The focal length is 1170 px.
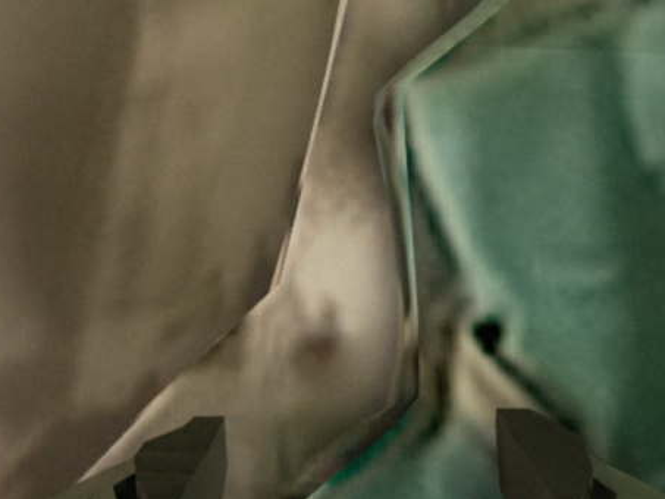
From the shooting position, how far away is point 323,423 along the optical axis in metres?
0.159

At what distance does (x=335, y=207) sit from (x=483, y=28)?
34 mm

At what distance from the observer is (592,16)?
0.559ft

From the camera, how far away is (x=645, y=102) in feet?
0.541

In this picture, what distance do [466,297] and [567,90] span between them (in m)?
0.034

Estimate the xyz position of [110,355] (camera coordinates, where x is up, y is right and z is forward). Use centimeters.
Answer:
(-1.7, -3.6, 18.9)

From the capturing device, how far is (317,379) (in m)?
0.161

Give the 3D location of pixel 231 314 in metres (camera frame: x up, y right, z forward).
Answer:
(-0.011, -0.017, 0.191)

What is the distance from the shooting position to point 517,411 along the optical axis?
0.147 m

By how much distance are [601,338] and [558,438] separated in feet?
0.071

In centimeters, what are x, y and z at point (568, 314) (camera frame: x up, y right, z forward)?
(-0.9, 3.2, 15.6)

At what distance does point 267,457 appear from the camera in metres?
0.158

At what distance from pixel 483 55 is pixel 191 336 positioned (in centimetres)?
6.5

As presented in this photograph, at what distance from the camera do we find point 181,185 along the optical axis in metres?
0.198

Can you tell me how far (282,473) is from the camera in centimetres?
15.7

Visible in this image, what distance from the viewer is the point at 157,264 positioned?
0.636 ft

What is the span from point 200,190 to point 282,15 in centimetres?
3.6

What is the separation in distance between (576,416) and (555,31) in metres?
0.056
